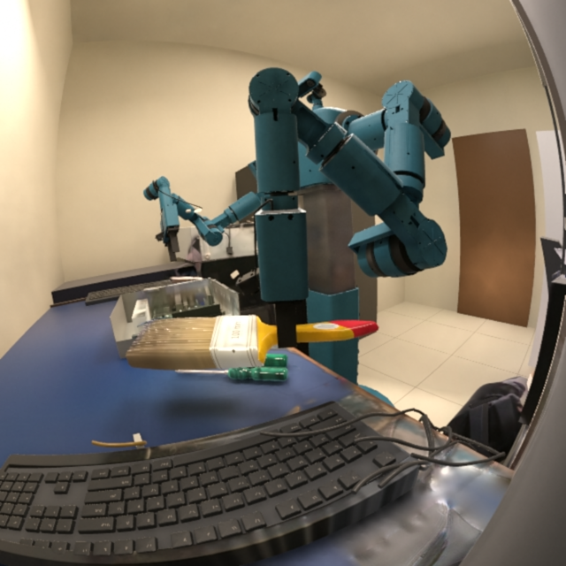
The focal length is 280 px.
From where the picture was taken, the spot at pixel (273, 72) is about 24.4 cm away.
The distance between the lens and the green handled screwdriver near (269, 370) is 41.6 cm.
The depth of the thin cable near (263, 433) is 22.6 cm.
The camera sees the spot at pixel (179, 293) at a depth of 81.2 cm.
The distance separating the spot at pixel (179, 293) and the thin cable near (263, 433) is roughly 66.7 cm.
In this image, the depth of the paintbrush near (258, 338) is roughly 33.1 cm.
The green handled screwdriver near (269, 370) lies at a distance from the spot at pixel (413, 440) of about 23.9 cm.
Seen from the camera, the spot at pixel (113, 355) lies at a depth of 52.3 cm.
